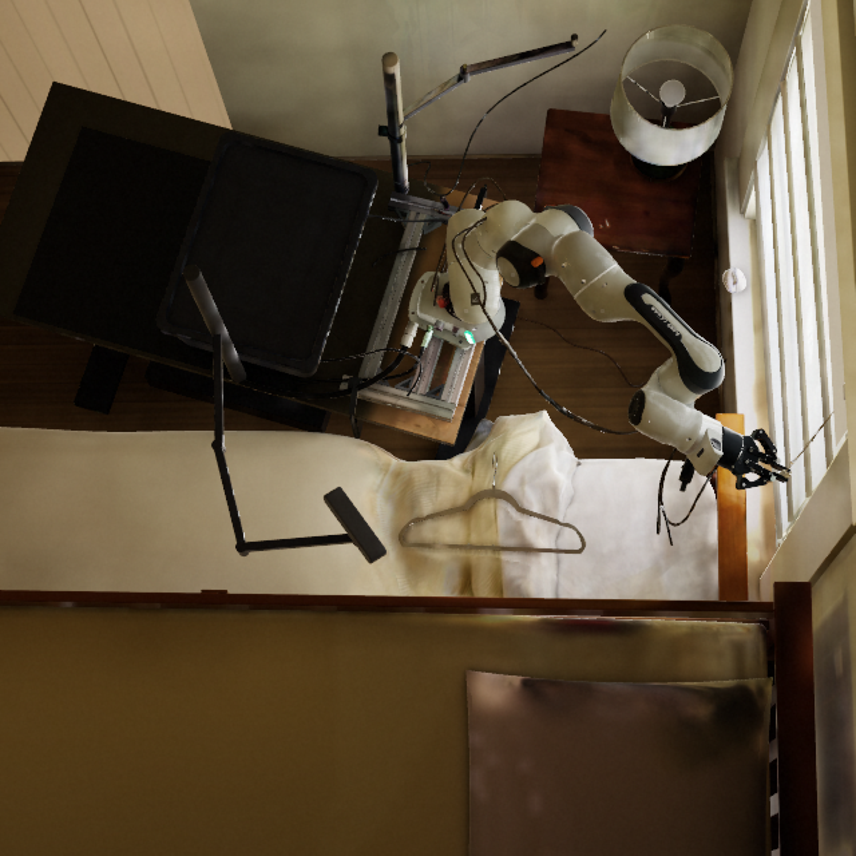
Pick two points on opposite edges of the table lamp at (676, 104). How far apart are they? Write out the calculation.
Actual span ≈ 26.7 cm
Edge pixels: (615, 87), (723, 118)
Span in pixels = √((723 - 615)² + (118 - 87)²) = 112 px
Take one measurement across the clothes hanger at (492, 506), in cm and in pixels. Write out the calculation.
Actual span ≈ 16.6 cm
Edge pixels: (491, 549), (494, 476)
Span in pixels = √((494 - 491)² + (549 - 476)²) = 73 px
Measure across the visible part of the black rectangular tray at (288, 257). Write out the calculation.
Actual span ≈ 39.2 cm
Edge pixels: (188, 225), (347, 277)
Span in pixels = √((347 - 188)² + (277 - 225)²) = 167 px
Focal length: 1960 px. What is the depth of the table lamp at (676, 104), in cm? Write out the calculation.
Distance = focal length × actual span / span in pixels = 1960 × 26.7 / 112 = 467.2 cm
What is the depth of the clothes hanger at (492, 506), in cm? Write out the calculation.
Distance = focal length × actual span / span in pixels = 1960 × 16.6 / 73 = 445.7 cm
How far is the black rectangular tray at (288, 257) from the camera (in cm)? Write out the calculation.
Distance = focal length × actual span / span in pixels = 1960 × 39.2 / 167 = 460.1 cm
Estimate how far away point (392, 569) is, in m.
4.538
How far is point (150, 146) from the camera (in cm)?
477.9
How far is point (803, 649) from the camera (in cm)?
341.4
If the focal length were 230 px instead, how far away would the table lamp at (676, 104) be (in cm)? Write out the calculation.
Distance = focal length × actual span / span in pixels = 230 × 26.7 / 112 = 54.8 cm
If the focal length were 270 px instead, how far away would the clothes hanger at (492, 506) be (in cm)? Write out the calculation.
Distance = focal length × actual span / span in pixels = 270 × 16.6 / 73 = 61.4 cm
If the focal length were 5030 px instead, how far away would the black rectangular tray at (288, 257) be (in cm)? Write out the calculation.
Distance = focal length × actual span / span in pixels = 5030 × 39.2 / 167 = 1180.7 cm
